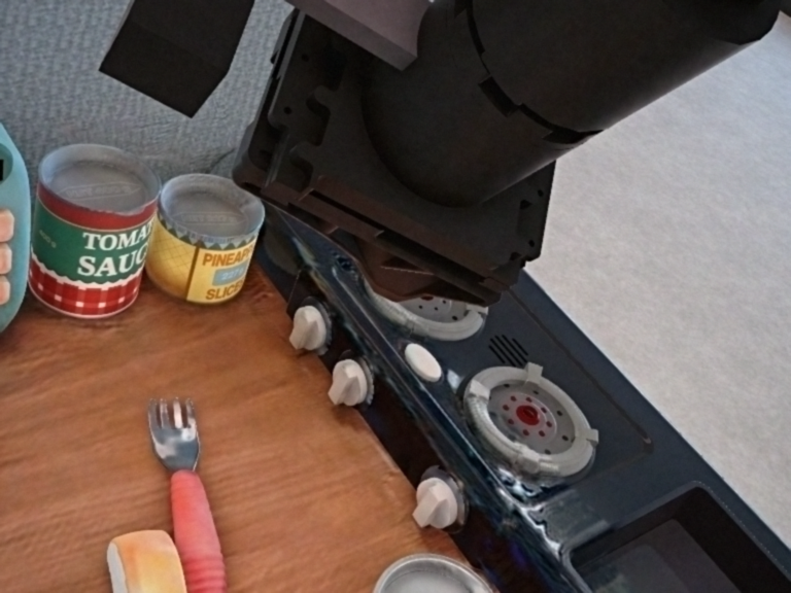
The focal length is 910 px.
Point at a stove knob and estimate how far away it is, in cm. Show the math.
Location: (435, 495)
Opposite edges: (433, 526), (437, 477)
Size in the image = sqrt((437 - 433)**2 + (526 - 477)**2) = 49 px
True size ~ 2.9 cm
Depth = focal length * true size / size in the image = 910 * 2.9 / 49 = 53.9 cm
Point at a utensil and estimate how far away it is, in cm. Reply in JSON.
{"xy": [169, 445], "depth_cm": 49.2}
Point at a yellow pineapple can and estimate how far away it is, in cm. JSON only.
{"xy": [226, 269], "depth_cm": 57.0}
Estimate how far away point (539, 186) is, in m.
0.309
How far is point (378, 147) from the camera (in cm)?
26.7
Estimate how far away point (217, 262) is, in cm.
56.2
